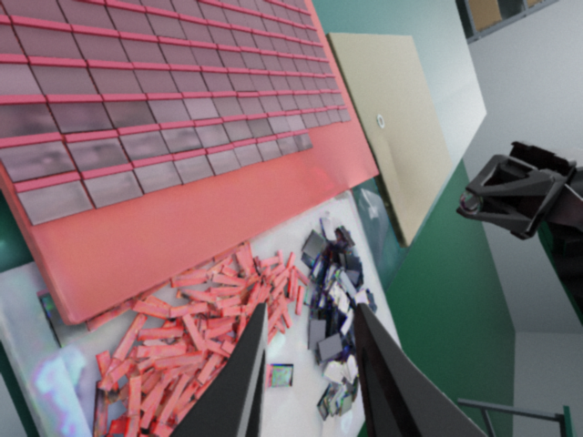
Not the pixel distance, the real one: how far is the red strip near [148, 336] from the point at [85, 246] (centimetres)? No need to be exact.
Roughly 7cm.

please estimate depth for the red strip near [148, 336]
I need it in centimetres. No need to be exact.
Roughly 21cm.

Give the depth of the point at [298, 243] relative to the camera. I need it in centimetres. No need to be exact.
Roughly 36cm.

